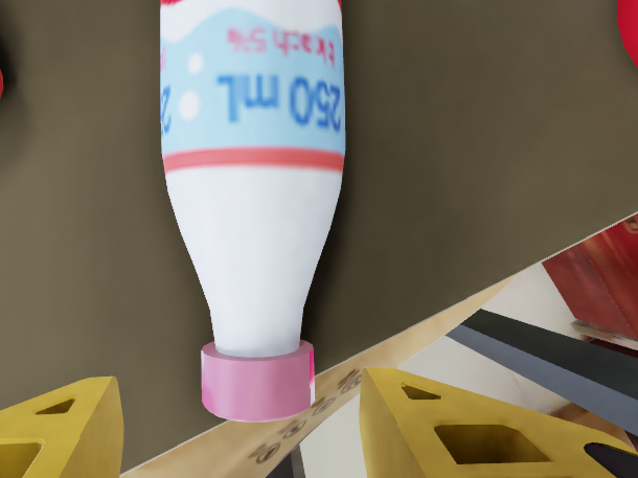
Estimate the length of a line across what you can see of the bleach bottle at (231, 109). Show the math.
Actual size ≈ 4.2 cm
Edge pixels: (161, 110), (344, 109)
Size in pixels = √((344 − 161)² + (110 − 109)²) = 183 px
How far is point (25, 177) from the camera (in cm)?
15.3
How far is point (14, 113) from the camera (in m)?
0.155
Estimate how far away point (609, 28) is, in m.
0.154
